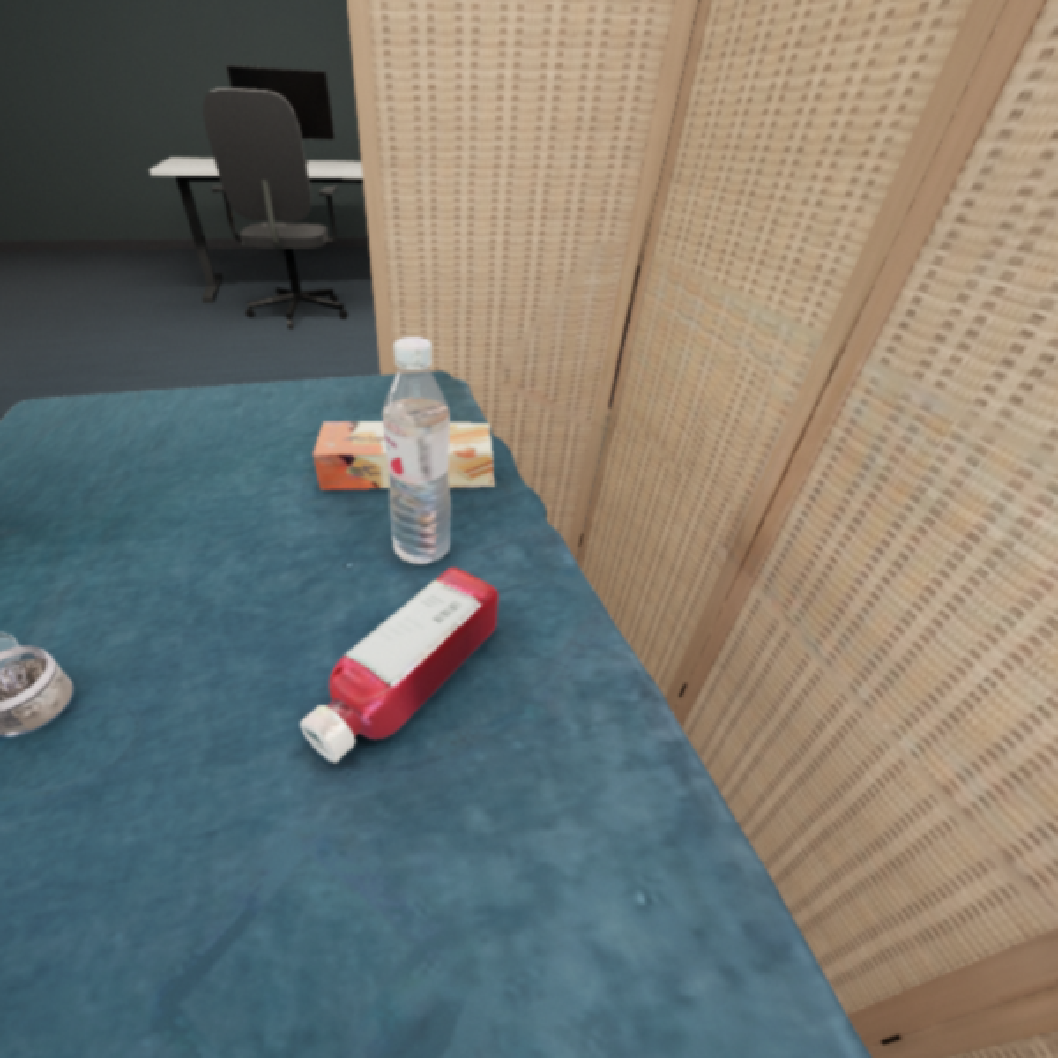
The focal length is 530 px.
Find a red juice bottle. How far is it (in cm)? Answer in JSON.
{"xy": [452, 616], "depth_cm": 44.7}
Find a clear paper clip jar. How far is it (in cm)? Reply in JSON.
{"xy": [4, 723], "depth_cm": 40.2}
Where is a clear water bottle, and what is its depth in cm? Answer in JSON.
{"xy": [427, 473], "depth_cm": 50.7}
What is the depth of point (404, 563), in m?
0.583
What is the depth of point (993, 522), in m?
0.492
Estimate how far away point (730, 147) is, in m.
0.736
